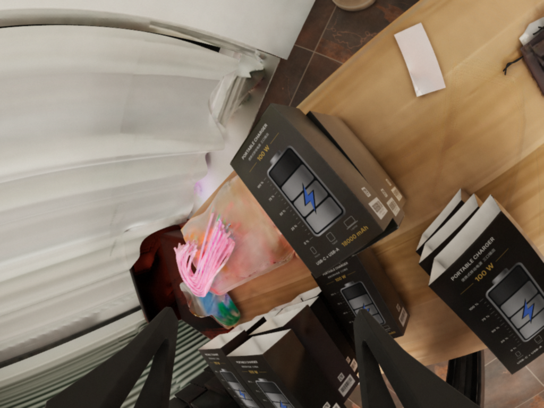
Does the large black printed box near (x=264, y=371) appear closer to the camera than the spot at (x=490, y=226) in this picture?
no
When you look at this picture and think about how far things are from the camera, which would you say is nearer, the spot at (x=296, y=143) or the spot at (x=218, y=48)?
the spot at (x=296, y=143)
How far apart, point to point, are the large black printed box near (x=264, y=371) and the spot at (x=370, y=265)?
approximately 0.234 m
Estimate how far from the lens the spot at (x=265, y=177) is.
approximately 0.283 m
